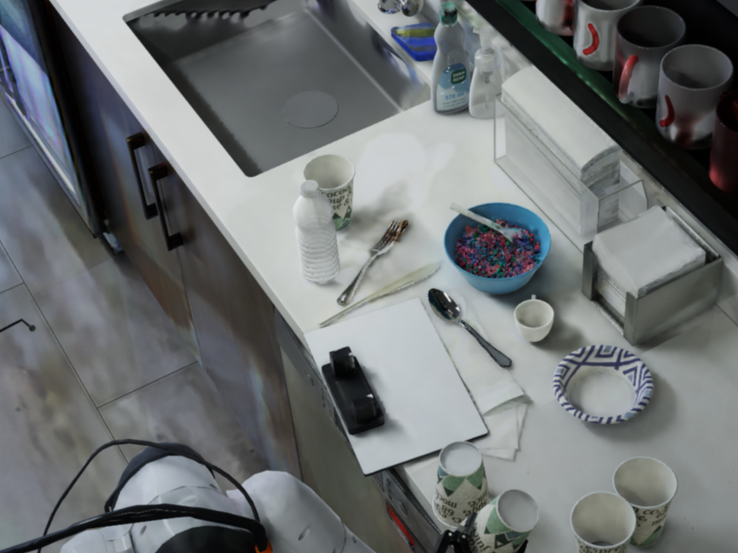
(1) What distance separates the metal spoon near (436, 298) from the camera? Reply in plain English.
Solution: Close to 2.54 m.
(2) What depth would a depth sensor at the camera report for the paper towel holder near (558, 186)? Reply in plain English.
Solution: The paper towel holder near (558, 186) sits about 2.58 m away.
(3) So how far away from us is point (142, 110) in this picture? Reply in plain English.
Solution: It's roughly 2.93 m from the lens.
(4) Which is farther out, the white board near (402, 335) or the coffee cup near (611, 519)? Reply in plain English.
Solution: The white board, it's more distant.
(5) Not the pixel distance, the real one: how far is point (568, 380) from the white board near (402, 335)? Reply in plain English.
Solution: Roughly 0.28 m in a straight line.
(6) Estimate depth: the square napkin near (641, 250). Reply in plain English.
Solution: It's about 2.43 m away.
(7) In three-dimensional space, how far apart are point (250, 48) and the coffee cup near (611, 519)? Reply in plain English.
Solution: My estimate is 1.51 m.
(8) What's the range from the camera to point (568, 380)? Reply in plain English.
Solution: I'd estimate 2.41 m.
